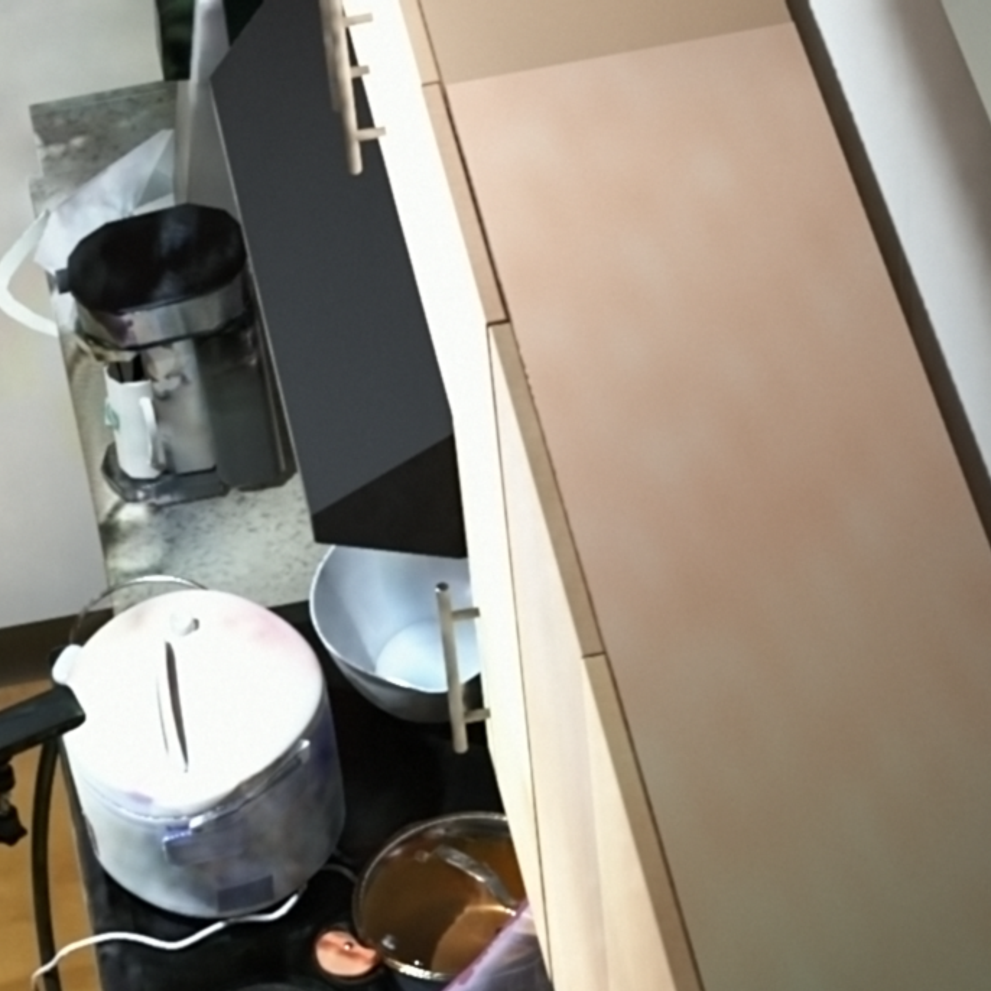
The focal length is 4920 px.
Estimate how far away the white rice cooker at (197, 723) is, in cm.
507.0
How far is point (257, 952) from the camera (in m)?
5.069
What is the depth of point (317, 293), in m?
4.460
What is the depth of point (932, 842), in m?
3.315
